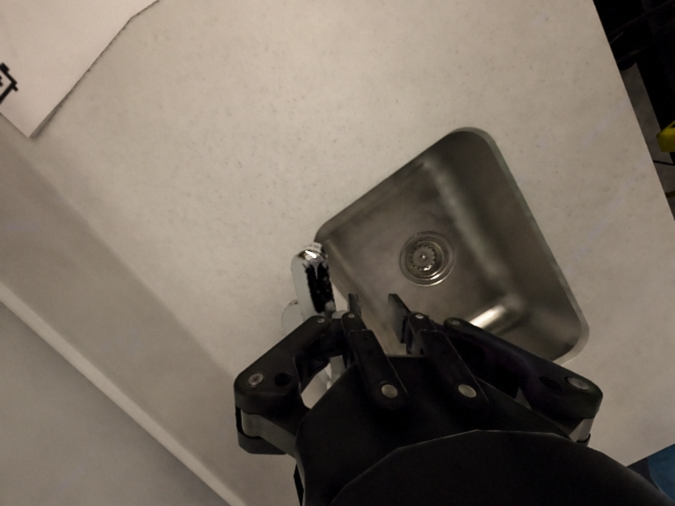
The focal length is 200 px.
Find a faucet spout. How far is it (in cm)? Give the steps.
Pixel: (315, 275)
Edges: (294, 285), (331, 280)
Size in the image = √((331 - 294)² + (285 - 280)²) = 37 px
Real size ≈ 2.4 cm
Distance = focal length · real size / size in the image = 200 · 2.4 / 37 = 13.0 cm
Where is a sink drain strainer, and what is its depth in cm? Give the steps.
Pixel: (430, 260)
Edges: (407, 258), (444, 258)
Size in the image = 444 - 407 = 37 px
Real size ≈ 7.8 cm
Distance = focal length · real size / size in the image = 200 · 7.8 / 37 = 42.2 cm
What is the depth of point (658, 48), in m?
0.251
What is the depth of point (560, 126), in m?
0.244
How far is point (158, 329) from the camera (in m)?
0.256
